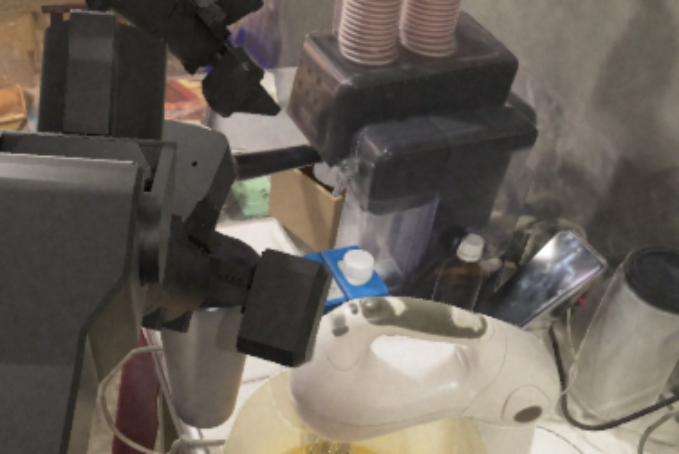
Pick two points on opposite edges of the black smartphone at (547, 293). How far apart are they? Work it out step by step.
True size ≈ 7.5 cm
Endpoints: (521, 267), (564, 311)
Size in pixels = sqrt((564 - 521)^2 + (311 - 267)^2) = 62 px
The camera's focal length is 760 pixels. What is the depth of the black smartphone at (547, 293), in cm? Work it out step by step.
Depth = focal length * true size / size in pixels = 760 * 7.5 / 62 = 91.9 cm
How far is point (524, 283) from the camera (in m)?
0.913
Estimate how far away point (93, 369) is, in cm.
25.4
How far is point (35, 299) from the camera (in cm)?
24.1
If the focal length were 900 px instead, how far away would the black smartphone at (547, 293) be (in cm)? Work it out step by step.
Depth = focal length * true size / size in pixels = 900 * 7.5 / 62 = 108.9 cm
